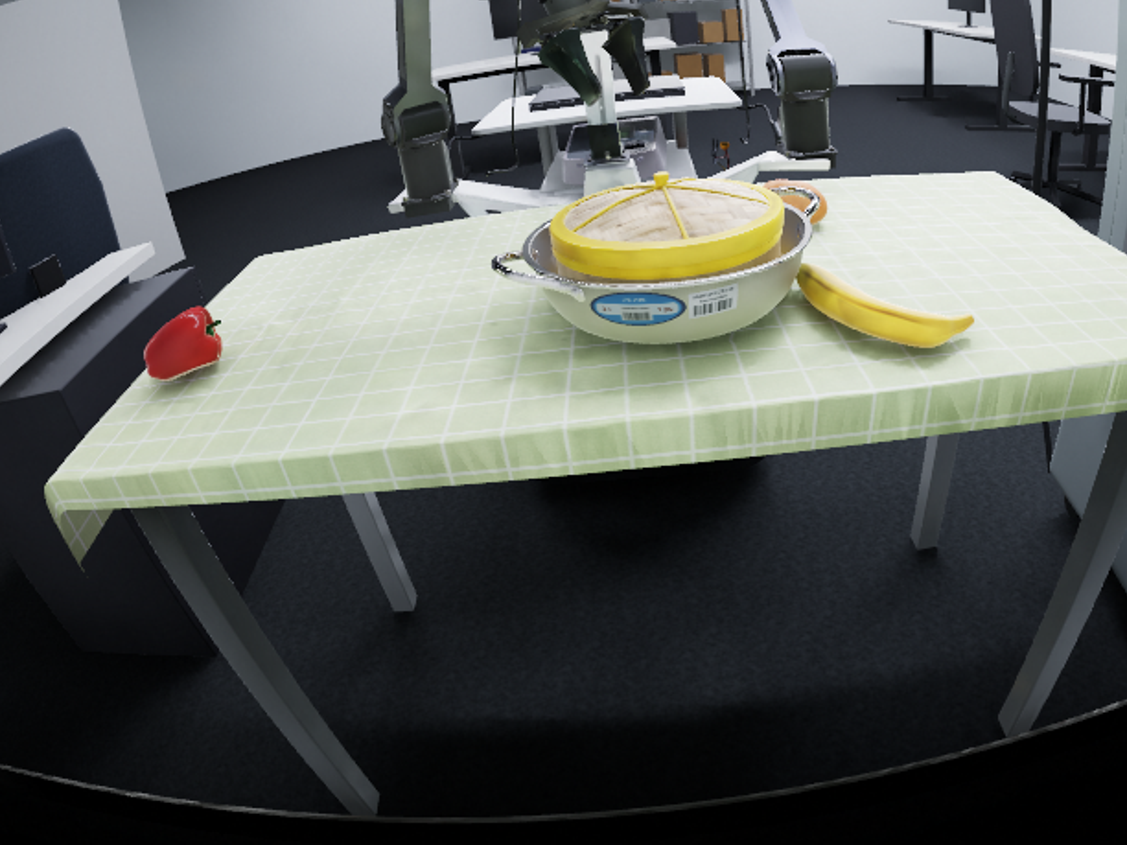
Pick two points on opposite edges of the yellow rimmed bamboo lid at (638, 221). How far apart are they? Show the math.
Physical size ≈ 21.4 cm
Edge pixels: (549, 229), (784, 209)
Apparent size = sqrt((784 - 549)^2 + (229 - 209)^2) = 236 px
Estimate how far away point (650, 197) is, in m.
0.633
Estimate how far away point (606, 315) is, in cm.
59.5
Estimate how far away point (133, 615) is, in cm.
117.8
